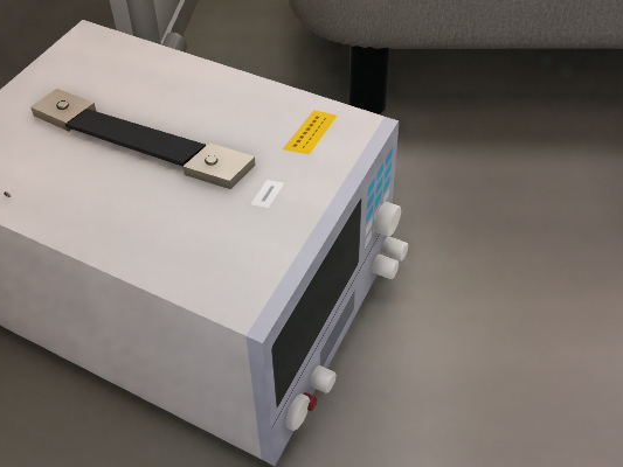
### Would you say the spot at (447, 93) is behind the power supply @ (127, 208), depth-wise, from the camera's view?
Yes.

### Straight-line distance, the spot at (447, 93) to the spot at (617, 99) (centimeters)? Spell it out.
Nineteen centimetres.

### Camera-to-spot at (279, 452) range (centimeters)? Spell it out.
Sixty-one centimetres.

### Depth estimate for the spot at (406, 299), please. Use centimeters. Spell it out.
Seventy-three centimetres.

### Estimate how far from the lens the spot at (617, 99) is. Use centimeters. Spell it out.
Ninety-three centimetres.

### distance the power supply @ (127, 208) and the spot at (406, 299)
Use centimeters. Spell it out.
Twenty-eight centimetres.

